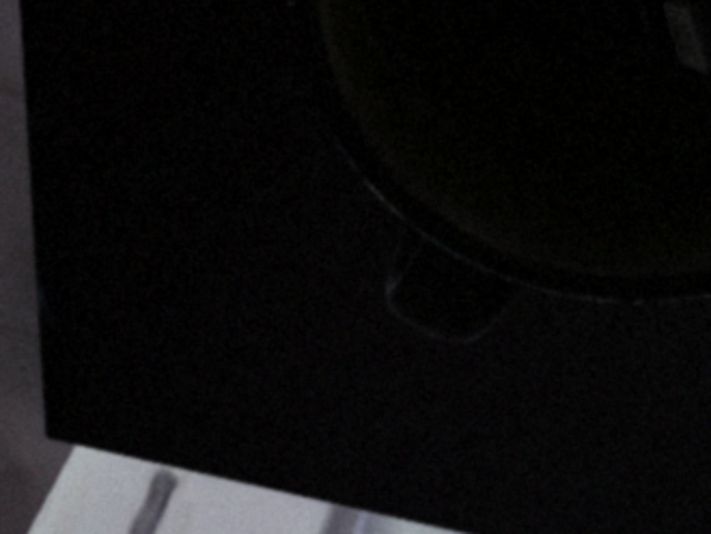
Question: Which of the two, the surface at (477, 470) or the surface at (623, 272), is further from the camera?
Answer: surface at (477, 470)

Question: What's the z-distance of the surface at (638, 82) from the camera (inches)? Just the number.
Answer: 9.8

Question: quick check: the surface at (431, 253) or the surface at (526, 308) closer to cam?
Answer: surface at (431, 253)

